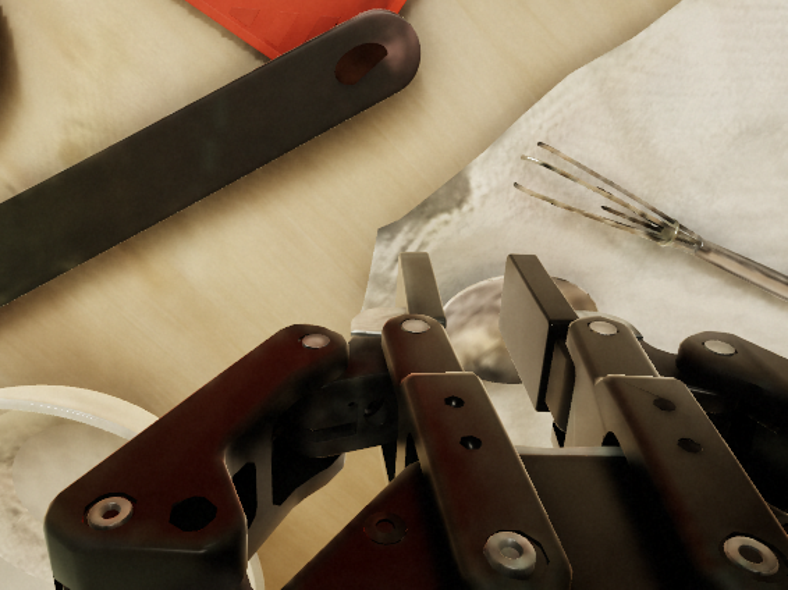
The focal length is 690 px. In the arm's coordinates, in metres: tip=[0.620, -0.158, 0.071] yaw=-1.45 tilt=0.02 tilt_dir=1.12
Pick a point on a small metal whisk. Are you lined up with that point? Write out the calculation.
Small metal whisk: at (739, 263)
Spot straight below the gripper: (446, 239)
Offset right in the picture ≈ 0.094 m
Offset up in the picture ≈ -0.010 m
Picture right, in the arm's axes = (cos(yaw), sin(yaw)) = (cos(-1.45), sin(-1.45)) = (0.121, -0.993)
Picture up, in the arm's axes = (-sin(yaw), cos(yaw)) = (0.993, 0.121)
Move = offset right × picture right + offset up × picture up = 0.094 × (0.121, -0.993) + (-0.010) × (0.993, 0.121) = (0.001, -0.095) m
Goal = tip + move = (0.620, -0.158) + (0.001, -0.095) = (0.621, -0.253) m
Distance to move = √(0.001² + (-0.095)²) = 0.095 m
Lined up (within 0.02 m)? 0.095 ≥ 0.02, so no
